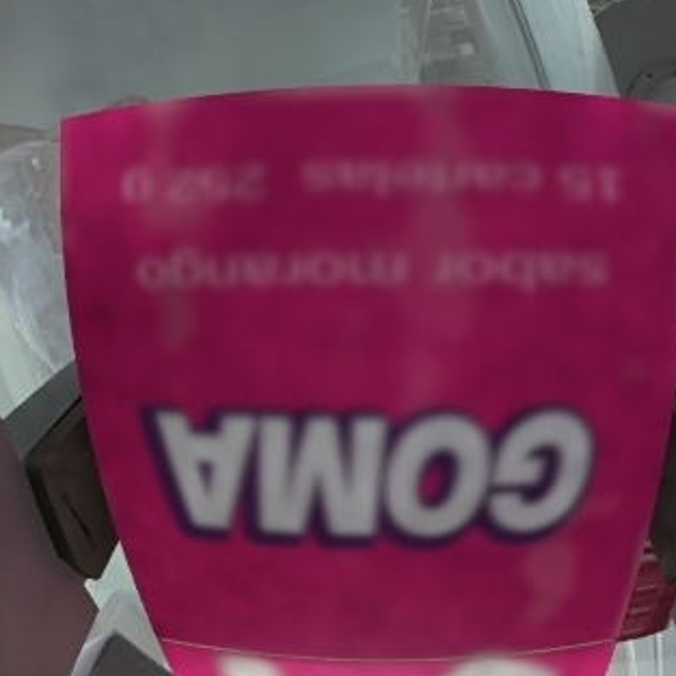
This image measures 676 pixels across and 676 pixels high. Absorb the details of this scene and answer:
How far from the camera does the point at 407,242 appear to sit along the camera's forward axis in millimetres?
37

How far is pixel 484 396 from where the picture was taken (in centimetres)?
3.9

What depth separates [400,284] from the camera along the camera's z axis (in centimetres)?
3.8

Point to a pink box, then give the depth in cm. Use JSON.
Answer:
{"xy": [327, 396], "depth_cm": 4.1}

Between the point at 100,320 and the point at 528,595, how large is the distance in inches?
1.89

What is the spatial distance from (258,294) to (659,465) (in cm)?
3.9

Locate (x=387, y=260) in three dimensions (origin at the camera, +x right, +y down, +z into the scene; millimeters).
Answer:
(4, -6, 38)

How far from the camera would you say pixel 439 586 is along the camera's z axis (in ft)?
0.148

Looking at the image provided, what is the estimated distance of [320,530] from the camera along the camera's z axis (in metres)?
0.045

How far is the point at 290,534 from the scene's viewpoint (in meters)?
0.045

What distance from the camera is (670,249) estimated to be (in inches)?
1.36

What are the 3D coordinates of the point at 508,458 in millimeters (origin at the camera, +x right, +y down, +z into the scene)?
(14, 10, 41)

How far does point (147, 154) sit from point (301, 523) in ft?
0.113

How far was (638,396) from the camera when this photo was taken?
0.038 m

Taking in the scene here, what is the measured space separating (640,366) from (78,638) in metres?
0.060
